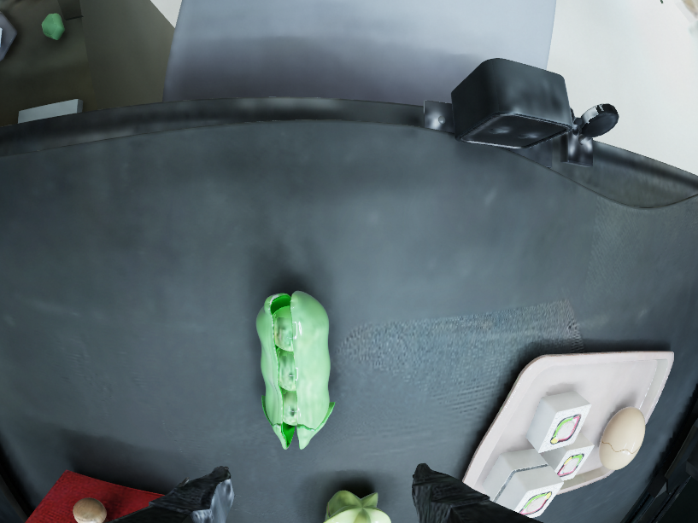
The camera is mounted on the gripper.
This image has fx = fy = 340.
What distance is the sushi slice at pixel [559, 413] from the camera at? Tell me briefly.
Somewhere near 186 mm.
Next: the toy sushi roll at pixel [528, 496] or the spot at pixel [601, 305], which is closer to the camera? Tell me briefly.
Should be the toy sushi roll at pixel [528, 496].
how far away is the spot at pixel [250, 204] from the camera in this shot
Tell me briefly.
About 158 mm.
Which is closer: the spot at pixel [603, 112], the spot at pixel [529, 287]? Tell me briefly.
The spot at pixel [603, 112] is closer.
Report the depth value at the spot at pixel [251, 363]. Tell me briefly.
It's about 176 mm away.
hey which is further back, the spot at pixel [301, 415] or the spot at pixel [239, 426]
Tell me briefly.
The farther one is the spot at pixel [239, 426].
how far between the sushi slice at pixel [559, 413] and the toy sushi roll at pixel [528, 496]
Tell me briefly.
Estimated: 60 mm.
